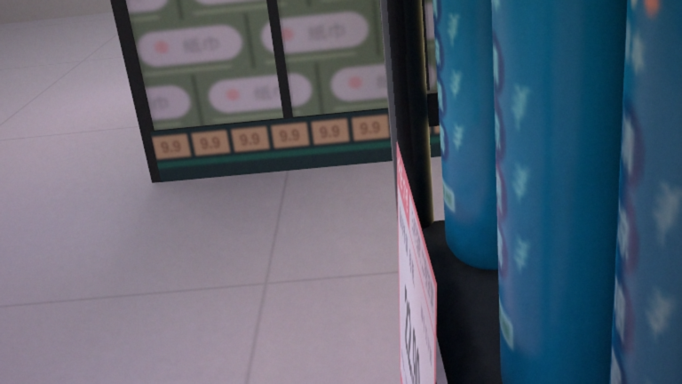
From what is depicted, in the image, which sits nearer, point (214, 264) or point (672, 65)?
point (672, 65)

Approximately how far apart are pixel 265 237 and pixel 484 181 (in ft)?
5.328

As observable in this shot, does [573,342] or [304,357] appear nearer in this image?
[573,342]

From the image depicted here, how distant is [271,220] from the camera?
1995 mm

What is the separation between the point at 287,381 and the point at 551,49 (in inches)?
49.40

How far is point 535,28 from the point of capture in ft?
0.594

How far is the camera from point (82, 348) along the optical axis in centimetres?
153.9

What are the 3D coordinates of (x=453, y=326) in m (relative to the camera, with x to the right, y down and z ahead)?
(0.043, 0.051, 0.286)

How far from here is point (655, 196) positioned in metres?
0.136

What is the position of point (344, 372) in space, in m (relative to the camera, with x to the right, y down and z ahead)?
(0.006, 0.329, 1.374)

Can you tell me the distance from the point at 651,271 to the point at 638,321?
0.044 ft

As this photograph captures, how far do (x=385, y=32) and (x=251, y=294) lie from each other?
1380mm

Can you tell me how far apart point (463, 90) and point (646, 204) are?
0.158m

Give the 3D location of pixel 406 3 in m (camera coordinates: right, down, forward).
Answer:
(0.028, -0.080, 0.318)

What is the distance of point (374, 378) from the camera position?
1351 mm

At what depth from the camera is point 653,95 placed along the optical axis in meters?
0.131

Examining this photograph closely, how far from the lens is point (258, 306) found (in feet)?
5.289

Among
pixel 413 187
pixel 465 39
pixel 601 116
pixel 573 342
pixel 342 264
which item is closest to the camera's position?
pixel 601 116

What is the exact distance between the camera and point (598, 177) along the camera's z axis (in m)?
0.192

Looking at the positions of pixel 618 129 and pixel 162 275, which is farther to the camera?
pixel 162 275

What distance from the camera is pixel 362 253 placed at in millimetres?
1774

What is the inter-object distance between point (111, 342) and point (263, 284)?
347 millimetres

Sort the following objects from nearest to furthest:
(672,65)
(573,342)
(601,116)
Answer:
1. (672,65)
2. (601,116)
3. (573,342)
